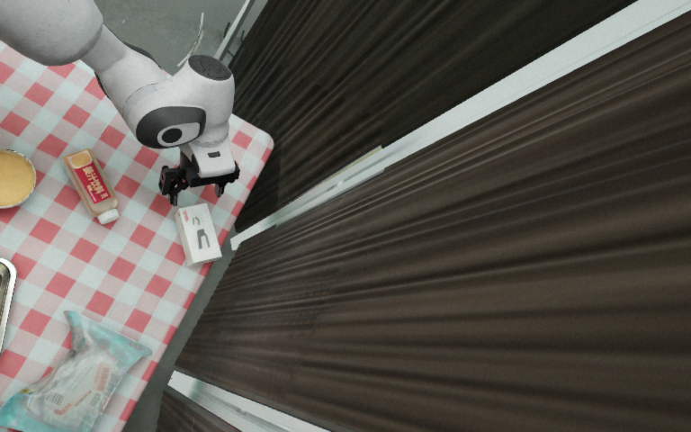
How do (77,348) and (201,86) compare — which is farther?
(77,348)

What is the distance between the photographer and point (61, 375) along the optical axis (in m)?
0.911

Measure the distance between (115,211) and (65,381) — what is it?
338mm

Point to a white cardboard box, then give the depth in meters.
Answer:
(193, 225), 1.072 meters

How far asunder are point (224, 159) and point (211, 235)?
0.889 feet

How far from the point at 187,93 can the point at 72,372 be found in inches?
22.50

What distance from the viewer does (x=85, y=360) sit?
3.065 feet

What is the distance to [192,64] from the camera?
0.770 meters

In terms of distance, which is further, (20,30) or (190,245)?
(190,245)

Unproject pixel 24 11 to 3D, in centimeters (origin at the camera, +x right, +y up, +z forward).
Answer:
(-32.8, 20.9, 50.4)

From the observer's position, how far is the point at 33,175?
37.81 inches

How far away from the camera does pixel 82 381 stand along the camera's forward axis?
924 millimetres

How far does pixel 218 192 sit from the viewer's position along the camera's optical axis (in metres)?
1.037

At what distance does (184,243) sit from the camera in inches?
42.63

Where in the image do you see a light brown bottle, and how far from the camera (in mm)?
(99, 193), 1014 mm

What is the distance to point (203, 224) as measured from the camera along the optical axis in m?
1.083

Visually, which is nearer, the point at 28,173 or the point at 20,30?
the point at 20,30

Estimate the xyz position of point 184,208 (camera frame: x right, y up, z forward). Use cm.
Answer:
(-34.9, 1.7, 107.1)

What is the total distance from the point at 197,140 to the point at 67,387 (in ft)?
1.700
